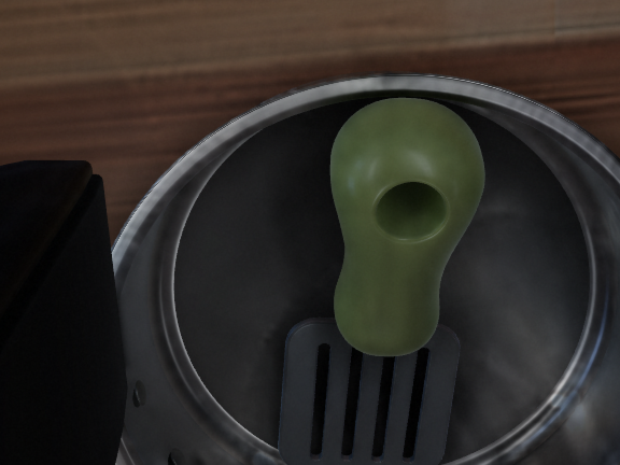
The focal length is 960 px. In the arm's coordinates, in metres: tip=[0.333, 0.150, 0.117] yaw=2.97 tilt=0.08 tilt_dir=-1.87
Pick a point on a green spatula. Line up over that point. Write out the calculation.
Green spatula: at (412, 156)
Going straight down, the gripper lands at: (406, 92)
Offset right in the image ≈ 0.000 m
Offset up in the image ≈ -0.006 m
Image right, in the arm's axes = (cos(yaw), sin(yaw)) = (cos(2.97), sin(2.97)) = (-0.985, 0.171)
Image up, in the arm's axes = (-sin(yaw), cos(yaw)) = (-0.171, -0.985)
Move = offset right × image right + offset up × image up = 0.000 × (-0.985, 0.171) + (-0.006) × (-0.171, -0.985) = (0.001, 0.006) m
Goal = tip + move = (0.333, 0.150) + (0.001, 0.006) = (0.334, 0.156) m
Length of the move = √(0.001² + 0.006²) = 0.006 m
Already lined up (within 0.02 m)? 0.006 < 0.02, so yes
